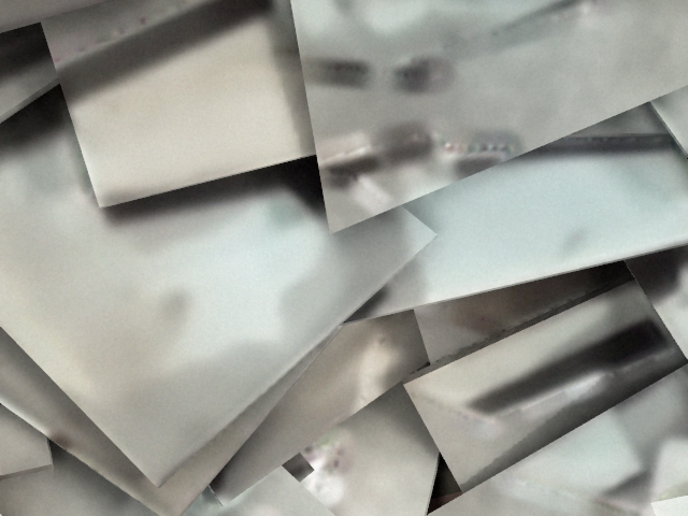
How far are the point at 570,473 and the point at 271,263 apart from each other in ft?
0.250

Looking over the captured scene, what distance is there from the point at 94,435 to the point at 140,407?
1.5cm

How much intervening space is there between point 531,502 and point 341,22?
0.110 metres

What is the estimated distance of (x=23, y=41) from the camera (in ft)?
1.694

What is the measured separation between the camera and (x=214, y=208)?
51.6 centimetres

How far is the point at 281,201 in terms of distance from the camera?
515 mm

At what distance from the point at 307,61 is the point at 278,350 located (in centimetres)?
5.8

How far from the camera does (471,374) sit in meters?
0.529

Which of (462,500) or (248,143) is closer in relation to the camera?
(248,143)

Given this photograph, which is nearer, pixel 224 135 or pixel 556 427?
pixel 224 135

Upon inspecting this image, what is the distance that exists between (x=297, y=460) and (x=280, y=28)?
0.309 ft

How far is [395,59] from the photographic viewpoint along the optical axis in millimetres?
496

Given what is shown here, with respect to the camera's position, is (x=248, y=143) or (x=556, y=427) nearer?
(x=248, y=143)

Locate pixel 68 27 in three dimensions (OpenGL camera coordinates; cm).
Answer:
(-5.4, 4.5, -50.4)

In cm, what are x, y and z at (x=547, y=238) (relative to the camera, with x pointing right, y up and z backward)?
(4.1, 0.4, -51.4)

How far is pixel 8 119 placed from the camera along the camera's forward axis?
1.714ft

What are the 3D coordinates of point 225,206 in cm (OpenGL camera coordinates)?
(-2.4, 1.0, -51.6)

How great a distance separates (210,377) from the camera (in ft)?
1.678

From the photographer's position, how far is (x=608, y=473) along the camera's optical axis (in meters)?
0.526

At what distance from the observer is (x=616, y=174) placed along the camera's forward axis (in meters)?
0.514
